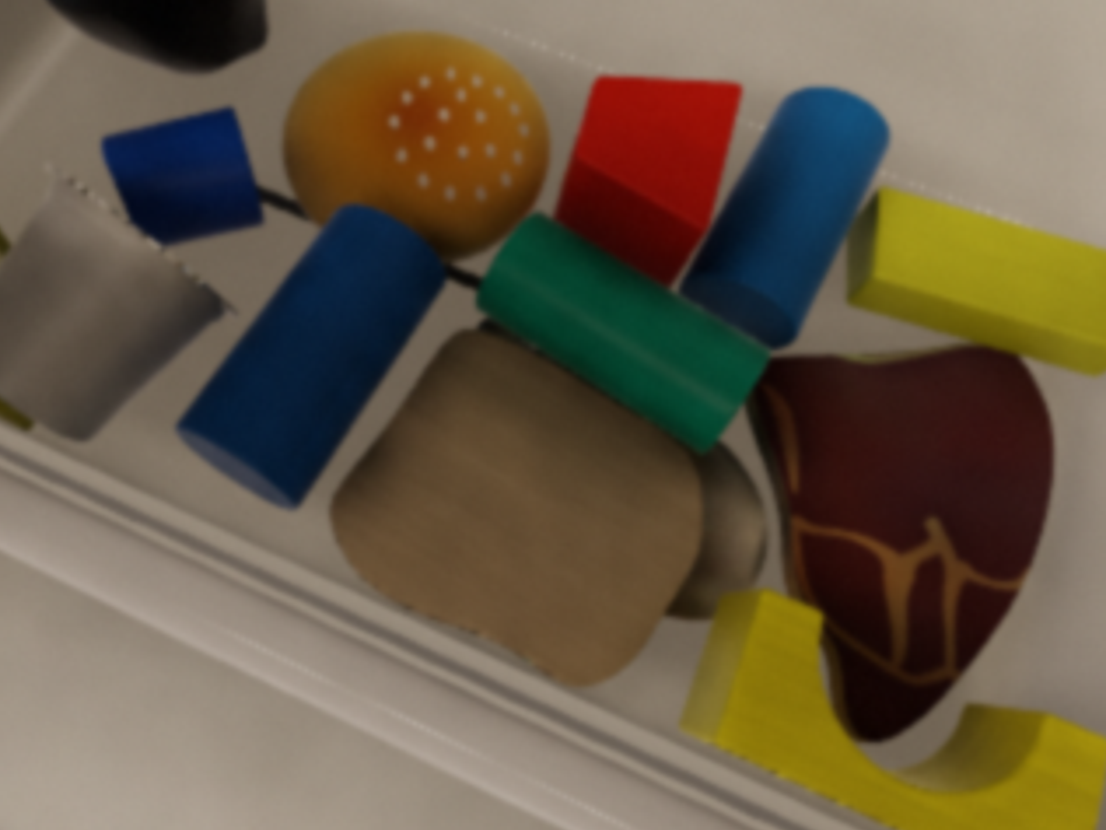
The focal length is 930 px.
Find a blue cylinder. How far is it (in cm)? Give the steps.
Position in the image: (747, 264)
Edge pixels: (735, 183), (845, 238)
Size in pixels = √((845 − 735)² + (238 − 183)²) = 123 px
Physical size ≈ 2.8 cm
Depth = focal length × physical size / size in pixels = 930 × 2.8 / 123 = 21.2 cm
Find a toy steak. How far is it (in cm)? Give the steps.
Position in the image: (925, 551)
Edge pixels: (884, 354), (958, 682)
Size in pixels = √((958 − 884)² + (682 − 354)²) = 336 px
Physical size ≈ 7.1 cm
Depth = focal length × physical size / size in pixels = 930 × 7.1 / 336 = 19.7 cm
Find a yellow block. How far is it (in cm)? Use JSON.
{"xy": [1013, 817], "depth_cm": 15.8}
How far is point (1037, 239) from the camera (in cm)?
22.0
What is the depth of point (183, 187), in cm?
20.8
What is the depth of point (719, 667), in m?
0.178
